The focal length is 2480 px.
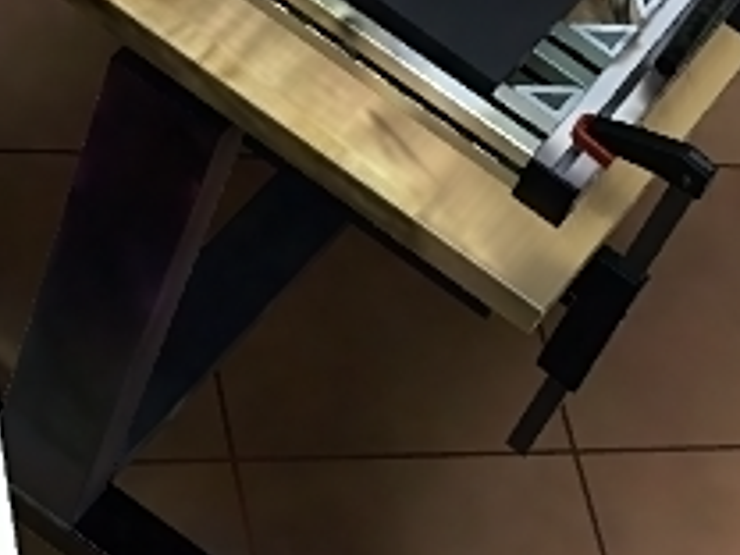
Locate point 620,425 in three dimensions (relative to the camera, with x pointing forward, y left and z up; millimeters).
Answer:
(2410, -245, -144)

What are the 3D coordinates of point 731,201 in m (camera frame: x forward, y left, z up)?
(2.627, -0.382, 0.081)

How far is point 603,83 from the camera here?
160.7 cm

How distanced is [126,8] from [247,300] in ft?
2.182

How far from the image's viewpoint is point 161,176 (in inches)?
66.23

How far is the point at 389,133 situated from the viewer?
1.583 m

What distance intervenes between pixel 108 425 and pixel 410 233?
0.442 m

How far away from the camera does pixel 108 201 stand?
1732 mm

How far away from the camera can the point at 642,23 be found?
1.660 metres

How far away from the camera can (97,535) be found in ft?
6.682

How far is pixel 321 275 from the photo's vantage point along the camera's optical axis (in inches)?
94.78

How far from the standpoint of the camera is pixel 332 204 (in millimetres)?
2293

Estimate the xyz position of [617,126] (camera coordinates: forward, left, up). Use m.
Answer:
(1.551, -0.154, 0.094)

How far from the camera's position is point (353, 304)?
7.871 ft
